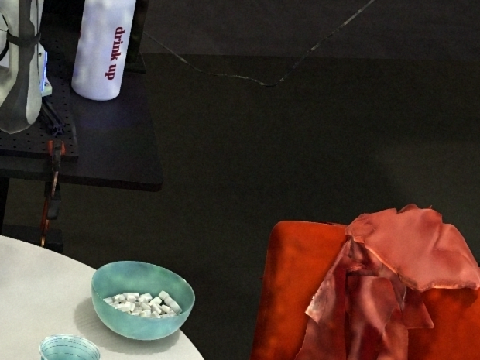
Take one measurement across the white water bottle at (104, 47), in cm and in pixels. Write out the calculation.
Physical size ≈ 9.1 cm
Edge pixels: (78, 43), (126, 52)
Size in the image = √((126 - 78)² + (52 - 43)²) = 49 px
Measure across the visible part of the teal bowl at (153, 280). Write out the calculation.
Physical size ≈ 17.3 cm
Edge pixels: (92, 300), (194, 300)
Size in the image = 194 - 92 = 102 px
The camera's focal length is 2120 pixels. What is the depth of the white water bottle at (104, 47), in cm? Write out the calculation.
Distance = focal length × physical size / size in the image = 2120 × 9.1 / 49 = 393.7 cm
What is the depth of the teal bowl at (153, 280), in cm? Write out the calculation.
Distance = focal length × physical size / size in the image = 2120 × 17.3 / 102 = 359.6 cm
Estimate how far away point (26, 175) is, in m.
3.700
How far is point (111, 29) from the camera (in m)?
3.886
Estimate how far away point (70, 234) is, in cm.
513.8
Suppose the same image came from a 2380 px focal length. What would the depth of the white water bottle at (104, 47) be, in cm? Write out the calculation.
Distance = focal length × physical size / size in the image = 2380 × 9.1 / 49 = 442.0 cm
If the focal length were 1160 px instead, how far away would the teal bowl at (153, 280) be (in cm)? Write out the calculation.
Distance = focal length × physical size / size in the image = 1160 × 17.3 / 102 = 196.7 cm
